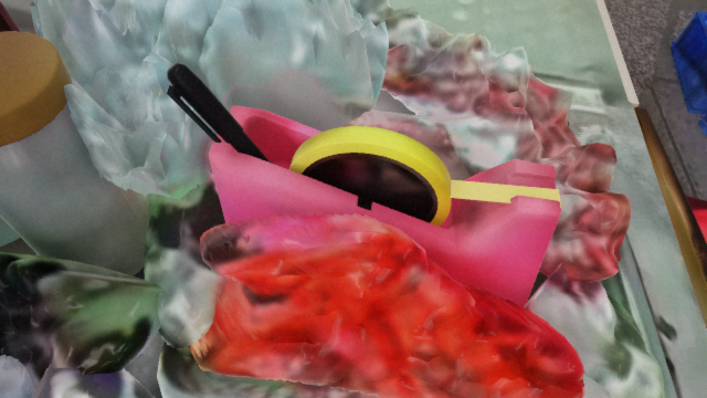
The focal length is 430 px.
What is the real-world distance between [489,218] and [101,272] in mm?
212

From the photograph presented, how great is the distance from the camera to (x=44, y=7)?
222 millimetres

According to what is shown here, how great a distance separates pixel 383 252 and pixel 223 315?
104 mm

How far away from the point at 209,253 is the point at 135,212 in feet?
0.273

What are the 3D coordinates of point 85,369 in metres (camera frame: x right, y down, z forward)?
(-0.129, 0.082, 0.207)

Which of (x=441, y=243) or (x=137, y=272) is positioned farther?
(x=137, y=272)

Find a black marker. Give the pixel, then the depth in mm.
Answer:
(176, 74), 181 mm

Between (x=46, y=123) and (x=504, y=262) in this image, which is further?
(x=504, y=262)

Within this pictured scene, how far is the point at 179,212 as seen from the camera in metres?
0.284

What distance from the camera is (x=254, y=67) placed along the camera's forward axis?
9.50 inches

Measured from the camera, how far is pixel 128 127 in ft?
0.766

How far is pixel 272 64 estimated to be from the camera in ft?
0.780

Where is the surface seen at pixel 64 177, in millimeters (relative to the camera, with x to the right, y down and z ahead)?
(-141, -11, 210)

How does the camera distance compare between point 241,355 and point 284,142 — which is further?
point 284,142

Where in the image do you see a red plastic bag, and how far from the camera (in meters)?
(338, 318), 0.206 meters

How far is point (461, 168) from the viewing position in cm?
36.0

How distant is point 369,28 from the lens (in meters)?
0.284

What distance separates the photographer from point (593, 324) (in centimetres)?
26.1

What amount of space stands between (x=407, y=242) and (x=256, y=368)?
0.341 ft
